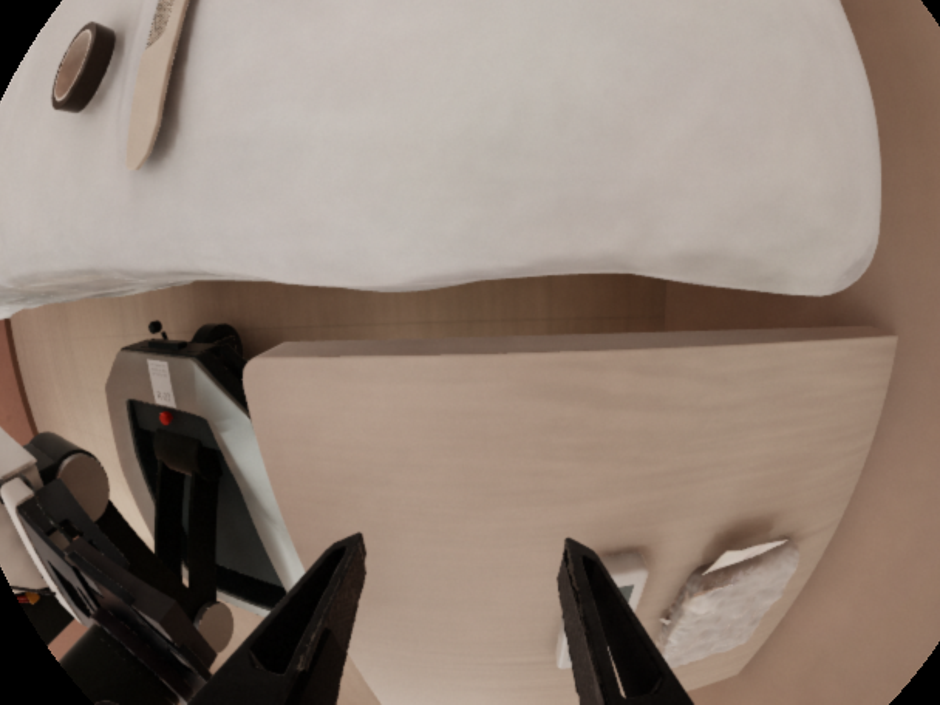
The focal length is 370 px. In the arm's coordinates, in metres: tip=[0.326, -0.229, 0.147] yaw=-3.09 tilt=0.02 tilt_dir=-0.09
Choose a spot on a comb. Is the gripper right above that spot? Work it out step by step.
Comb: pixel (150, 121)
Spot straight below the gripper: (479, 410)
Error right in the image ≈ -0.134 m
Error up in the image ≈ 0.144 m
Image right, in the arm's axes = (cos(yaw), sin(yaw)) = (cos(-3.09), sin(-3.09)) = (-0.999, -0.052)
Image up, in the arm's axes = (-sin(yaw), cos(yaw)) = (0.052, -0.999)
Move = error right * image right + error up * image up = -0.134 * (-0.999, -0.052) + 0.144 * (0.052, -0.999) = (0.141, -0.137) m
Goal = tip + move = (0.326, -0.229) + (0.141, -0.137) = (0.467, -0.366) m
Distance to move = sqrt(0.141^2 + (-0.137)^2) = 0.197 m
Lined up (within 0.02 m)? 0.197 >= 0.02, so no
